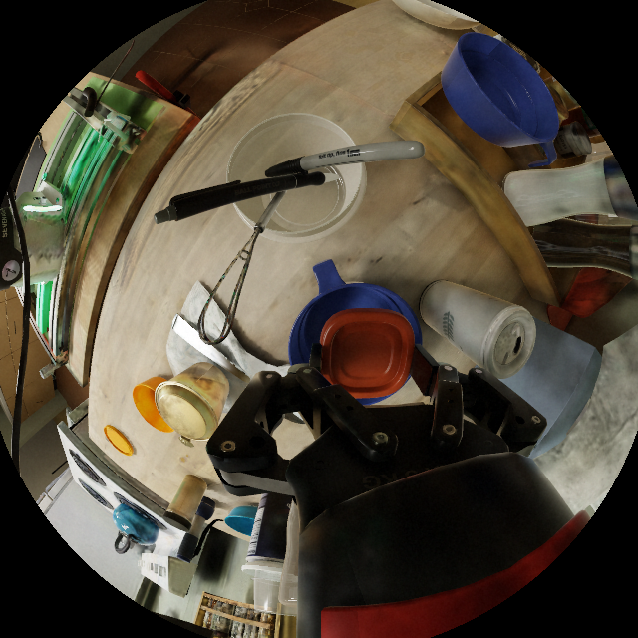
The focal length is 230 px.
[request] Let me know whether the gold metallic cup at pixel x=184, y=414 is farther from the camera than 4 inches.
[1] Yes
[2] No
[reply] [1]
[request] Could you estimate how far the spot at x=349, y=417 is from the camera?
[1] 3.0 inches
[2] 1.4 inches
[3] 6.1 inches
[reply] [1]
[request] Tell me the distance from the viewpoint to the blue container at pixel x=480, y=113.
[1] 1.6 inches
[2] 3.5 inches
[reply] [2]
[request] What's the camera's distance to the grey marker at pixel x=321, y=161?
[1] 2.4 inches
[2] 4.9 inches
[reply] [2]
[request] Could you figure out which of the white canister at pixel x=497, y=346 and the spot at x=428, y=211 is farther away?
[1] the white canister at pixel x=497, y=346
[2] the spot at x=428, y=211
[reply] [2]
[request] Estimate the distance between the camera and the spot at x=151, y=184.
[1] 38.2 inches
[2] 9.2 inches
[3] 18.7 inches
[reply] [2]
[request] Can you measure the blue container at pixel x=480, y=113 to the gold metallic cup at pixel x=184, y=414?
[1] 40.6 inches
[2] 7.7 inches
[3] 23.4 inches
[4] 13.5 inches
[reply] [4]
